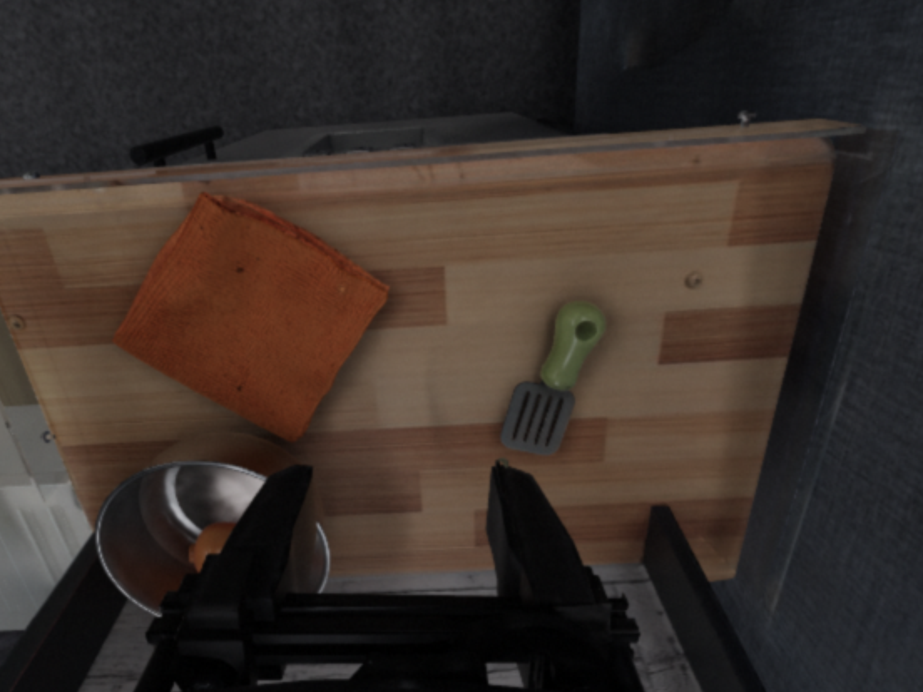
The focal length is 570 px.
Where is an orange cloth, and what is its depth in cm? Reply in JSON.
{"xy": [244, 331], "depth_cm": 28.1}
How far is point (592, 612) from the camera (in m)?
0.110
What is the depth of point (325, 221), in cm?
26.6
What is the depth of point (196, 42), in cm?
76.2
